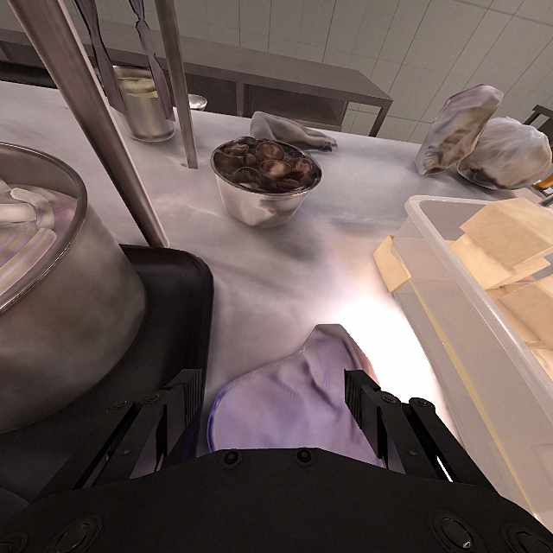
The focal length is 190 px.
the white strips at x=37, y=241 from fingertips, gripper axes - Left 6 in, then up 3 in, then forward 1 in.
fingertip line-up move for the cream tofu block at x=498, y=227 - Right 10 in, then up 5 in.
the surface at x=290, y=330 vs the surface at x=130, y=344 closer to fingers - The surface at x=290, y=330.
